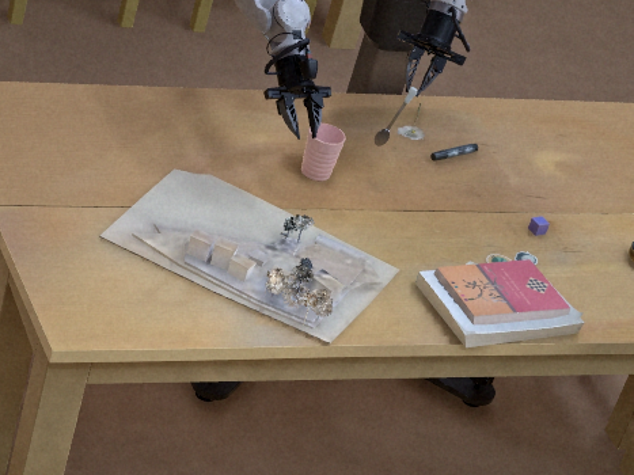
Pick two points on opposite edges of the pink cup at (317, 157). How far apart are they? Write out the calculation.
Real size ~ 12.4 cm
Edges: (309, 178), (330, 125)
Apparent size = sqrt((330 - 309)**2 + (178 - 125)**2) = 57 px
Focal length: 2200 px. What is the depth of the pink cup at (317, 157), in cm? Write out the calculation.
Distance = focal length * real size / apparent size = 2200 * 12.4 / 57 = 478.6 cm
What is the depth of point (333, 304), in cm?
433.9
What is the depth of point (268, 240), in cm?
447.2
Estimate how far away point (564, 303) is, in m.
4.449
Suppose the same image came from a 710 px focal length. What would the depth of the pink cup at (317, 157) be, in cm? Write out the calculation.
Distance = focal length * real size / apparent size = 710 * 12.4 / 57 = 154.5 cm
